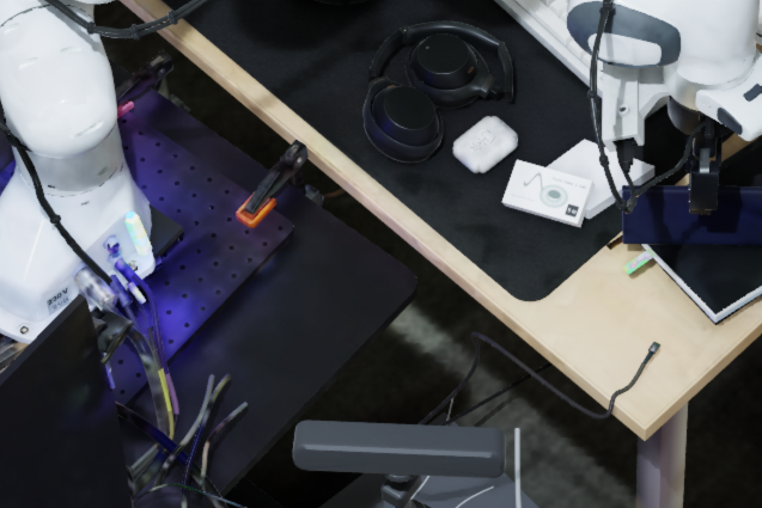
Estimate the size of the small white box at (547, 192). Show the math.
Physical span ~ 8.8 cm
Endpoints: (508, 181), (587, 204)
Apparent span = sqrt((587 - 508)**2 + (204 - 181)**2) = 82 px
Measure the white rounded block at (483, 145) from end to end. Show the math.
Physical span ~ 6.5 cm
Endpoints: (461, 163), (508, 126)
Apparent span = sqrt((508 - 461)**2 + (163 - 126)**2) = 60 px
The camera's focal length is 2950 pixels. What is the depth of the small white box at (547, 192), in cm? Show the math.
Distance = focal length * physical span / apparent span = 2950 * 8.8 / 82 = 316.6 cm
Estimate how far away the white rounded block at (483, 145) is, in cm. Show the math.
Distance = focal length * physical span / apparent span = 2950 * 6.5 / 60 = 319.6 cm
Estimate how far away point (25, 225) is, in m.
3.048
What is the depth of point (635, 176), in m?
3.124
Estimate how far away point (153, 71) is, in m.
3.271
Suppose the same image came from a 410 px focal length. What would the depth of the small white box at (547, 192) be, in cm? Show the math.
Distance = focal length * physical span / apparent span = 410 * 8.8 / 82 = 44.0 cm
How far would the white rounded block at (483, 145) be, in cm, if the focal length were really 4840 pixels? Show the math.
Distance = focal length * physical span / apparent span = 4840 * 6.5 / 60 = 524.3 cm
